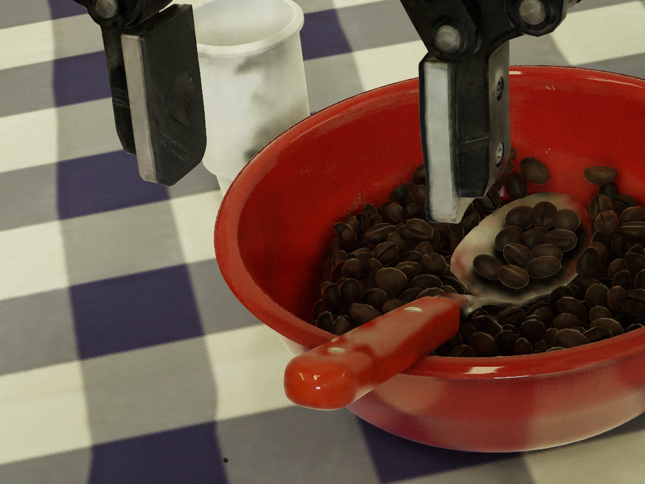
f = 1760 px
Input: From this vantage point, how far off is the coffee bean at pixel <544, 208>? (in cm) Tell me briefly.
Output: The camera is 56.1 centimetres from the coffee bean at pixel <544, 208>.
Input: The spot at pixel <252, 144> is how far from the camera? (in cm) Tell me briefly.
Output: Close to 59.5 centimetres.
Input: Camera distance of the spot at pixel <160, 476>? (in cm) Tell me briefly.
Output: 50.6 centimetres.
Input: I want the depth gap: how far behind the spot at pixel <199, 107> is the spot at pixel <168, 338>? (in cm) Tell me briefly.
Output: Around 15.5 centimetres deeper.
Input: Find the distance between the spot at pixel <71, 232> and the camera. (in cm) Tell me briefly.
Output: Close to 62.4 centimetres.
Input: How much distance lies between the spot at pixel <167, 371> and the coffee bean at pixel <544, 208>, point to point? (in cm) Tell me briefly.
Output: Around 13.0 centimetres, point to point.
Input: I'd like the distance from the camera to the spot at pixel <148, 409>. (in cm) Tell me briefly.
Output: Looks like 53.3 centimetres.
